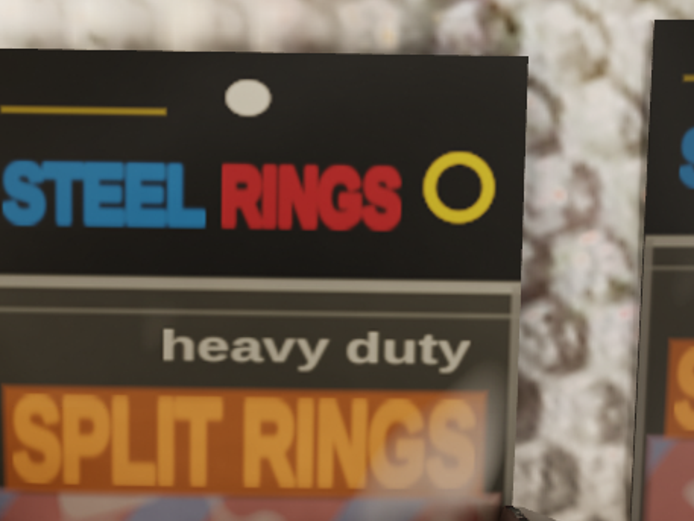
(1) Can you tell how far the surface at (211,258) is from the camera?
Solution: ~15.7 cm
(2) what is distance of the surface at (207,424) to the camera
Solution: ~15.8 cm
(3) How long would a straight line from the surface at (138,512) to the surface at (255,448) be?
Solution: ~1.7 cm
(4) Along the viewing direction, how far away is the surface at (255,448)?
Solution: ~15.8 cm
